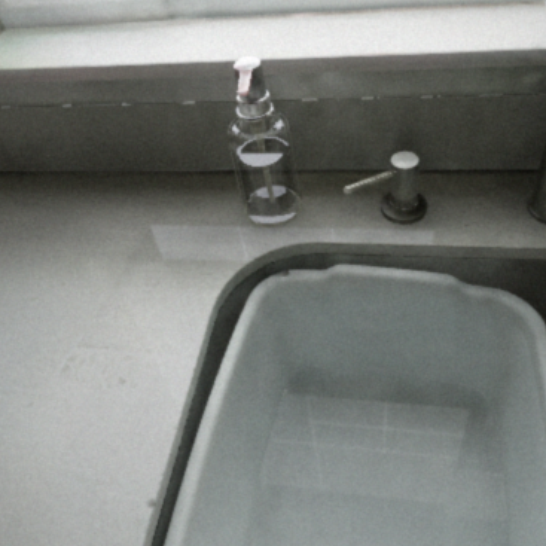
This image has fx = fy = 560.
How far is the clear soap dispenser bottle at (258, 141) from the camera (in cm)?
58.6
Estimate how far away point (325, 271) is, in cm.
62.3
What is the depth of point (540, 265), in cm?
58.8
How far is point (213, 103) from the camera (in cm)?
65.9
